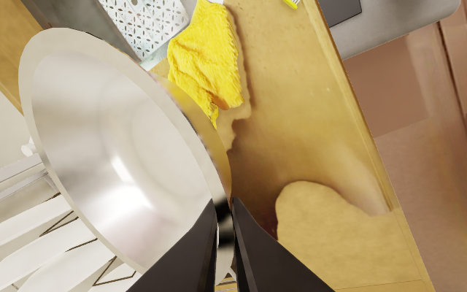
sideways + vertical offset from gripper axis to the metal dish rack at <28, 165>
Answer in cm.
It's 19.7cm to the left and 2.9cm down in the gripper's frame.
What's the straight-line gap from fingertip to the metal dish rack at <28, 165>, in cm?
About 22.3cm straight-line.
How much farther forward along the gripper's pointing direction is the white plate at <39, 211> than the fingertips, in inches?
4.2in.
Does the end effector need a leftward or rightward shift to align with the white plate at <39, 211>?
For the white plate at <39, 211>, it's left.
